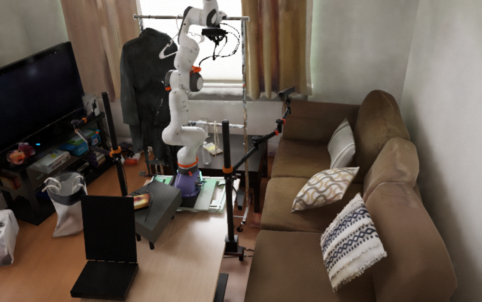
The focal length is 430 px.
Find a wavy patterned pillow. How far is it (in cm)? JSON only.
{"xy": [329, 180], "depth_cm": 277.4}
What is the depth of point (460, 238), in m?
2.369
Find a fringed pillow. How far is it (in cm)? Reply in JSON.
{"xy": [354, 253], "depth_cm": 217.4}
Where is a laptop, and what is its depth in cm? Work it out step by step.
Position in the image: (105, 219)
Edges: (102, 296), (111, 196)
Apparent size = √((111 − 102)² + (296 − 196)²) = 100 px
Physical size ≈ 45.9 cm
Distance = focal length × physical size ÷ apparent size = 430 × 45.9 ÷ 100 = 197.4 cm
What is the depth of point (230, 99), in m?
4.016
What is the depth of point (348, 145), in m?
3.135
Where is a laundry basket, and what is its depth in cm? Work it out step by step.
Position in the image: (68, 186)
Edges: (61, 173), (72, 233)
Apparent size = √((72 − 61)² + (233 − 173)²) = 61 px
Physical size ≈ 49.6 cm
Distance = focal length × physical size ÷ apparent size = 430 × 49.6 ÷ 61 = 349.6 cm
